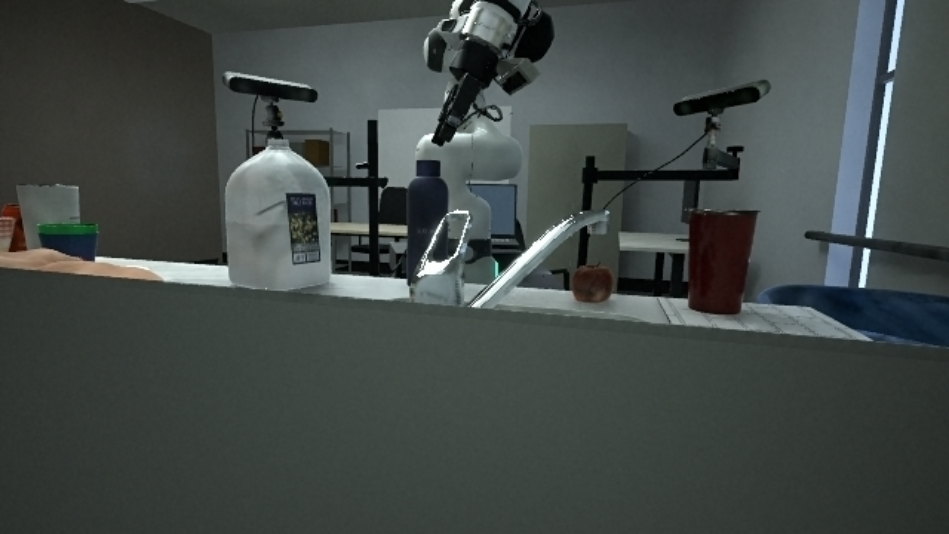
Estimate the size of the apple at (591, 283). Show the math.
Physical size ≈ 6.2 cm
Opposite edges: (572, 283), (613, 283)
Size in pixels = 613 - 572 = 41 px
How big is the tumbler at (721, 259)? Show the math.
Physical size ≈ 14.0 cm
Opposite edges: (719, 314), (723, 212)
Size in pixels = √((723 - 719)² + (314 - 212)²) = 102 px
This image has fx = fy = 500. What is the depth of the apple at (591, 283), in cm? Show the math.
Distance = focal length · physical size / size in pixels = 500 · 6.2 / 41 = 75.6 cm
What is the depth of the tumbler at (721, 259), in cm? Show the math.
Distance = focal length · physical size / size in pixels = 500 · 14.0 / 102 = 68.6 cm
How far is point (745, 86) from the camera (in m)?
0.873
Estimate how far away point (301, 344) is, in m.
0.256
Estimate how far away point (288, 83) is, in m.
0.982
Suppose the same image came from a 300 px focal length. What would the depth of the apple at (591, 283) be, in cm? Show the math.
Distance = focal length · physical size / size in pixels = 300 · 6.2 / 41 = 45.4 cm
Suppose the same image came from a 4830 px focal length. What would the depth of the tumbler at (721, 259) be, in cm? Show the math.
Distance = focal length · physical size / size in pixels = 4830 · 14.0 / 102 = 662.9 cm
